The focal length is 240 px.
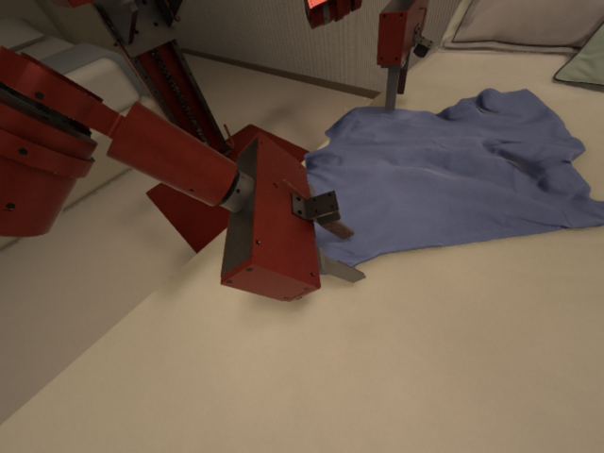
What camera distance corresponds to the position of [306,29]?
64.10 inches

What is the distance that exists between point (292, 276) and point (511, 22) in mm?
896

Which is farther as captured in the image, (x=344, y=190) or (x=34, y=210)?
(x=344, y=190)

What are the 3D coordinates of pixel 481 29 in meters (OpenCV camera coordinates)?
(0.490, -0.536, 0.662)

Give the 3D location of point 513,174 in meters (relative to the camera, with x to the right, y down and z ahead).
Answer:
(0.316, -0.078, 0.362)

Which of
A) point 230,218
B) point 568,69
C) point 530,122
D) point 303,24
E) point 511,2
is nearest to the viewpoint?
point 230,218

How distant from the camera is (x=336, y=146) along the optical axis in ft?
1.680

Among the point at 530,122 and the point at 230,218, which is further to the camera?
the point at 530,122

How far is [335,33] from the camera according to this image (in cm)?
150.6

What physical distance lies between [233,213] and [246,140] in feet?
3.165

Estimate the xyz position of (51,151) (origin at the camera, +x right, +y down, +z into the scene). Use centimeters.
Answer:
(-14.0, -4.2, 13.6)

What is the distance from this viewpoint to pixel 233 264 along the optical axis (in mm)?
185

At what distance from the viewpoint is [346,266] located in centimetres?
28.5

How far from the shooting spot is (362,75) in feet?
5.136

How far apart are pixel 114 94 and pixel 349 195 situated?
66.24 inches

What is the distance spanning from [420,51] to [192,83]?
2.166 ft

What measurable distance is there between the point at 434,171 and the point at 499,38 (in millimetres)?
559

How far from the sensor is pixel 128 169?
1603 millimetres

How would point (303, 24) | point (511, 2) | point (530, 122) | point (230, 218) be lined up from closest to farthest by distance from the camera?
point (230, 218) < point (530, 122) < point (511, 2) < point (303, 24)

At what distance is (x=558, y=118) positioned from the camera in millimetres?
453

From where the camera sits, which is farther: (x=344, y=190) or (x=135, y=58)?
(x=135, y=58)

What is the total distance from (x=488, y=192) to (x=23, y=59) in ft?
1.581

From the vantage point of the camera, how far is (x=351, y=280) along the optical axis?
311 mm
